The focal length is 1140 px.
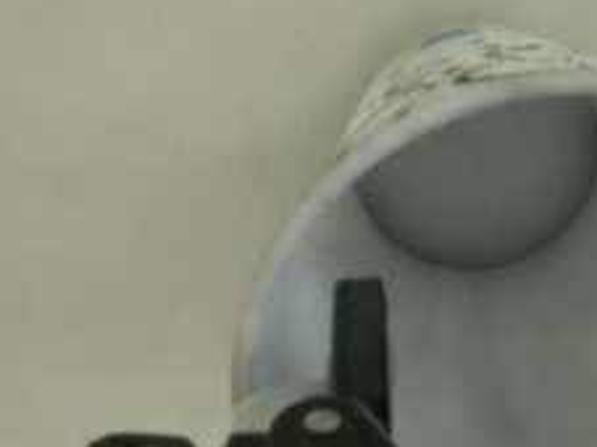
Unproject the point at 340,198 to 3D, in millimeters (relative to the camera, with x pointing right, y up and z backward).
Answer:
(9, 5, -235)

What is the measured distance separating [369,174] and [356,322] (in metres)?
0.105

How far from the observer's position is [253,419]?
13.5cm

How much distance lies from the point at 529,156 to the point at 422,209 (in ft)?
0.087

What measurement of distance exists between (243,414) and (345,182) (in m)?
0.031

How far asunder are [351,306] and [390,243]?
10.4cm

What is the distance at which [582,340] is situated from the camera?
22.4 cm

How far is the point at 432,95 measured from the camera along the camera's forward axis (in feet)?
0.521

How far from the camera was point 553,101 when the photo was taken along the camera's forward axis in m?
0.244

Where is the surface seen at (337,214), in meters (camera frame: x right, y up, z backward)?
(0.008, 0.002, -0.231)

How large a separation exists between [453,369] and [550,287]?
3.3 centimetres

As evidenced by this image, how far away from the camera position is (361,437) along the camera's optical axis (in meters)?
0.119

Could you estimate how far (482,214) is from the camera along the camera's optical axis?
0.834 ft

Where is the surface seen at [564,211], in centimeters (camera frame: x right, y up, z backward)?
(6.0, 0.3, -25.3)

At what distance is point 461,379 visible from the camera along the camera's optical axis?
0.731 ft

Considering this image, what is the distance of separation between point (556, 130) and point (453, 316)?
47 millimetres

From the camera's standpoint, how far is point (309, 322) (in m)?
0.196

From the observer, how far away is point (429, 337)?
0.763 ft
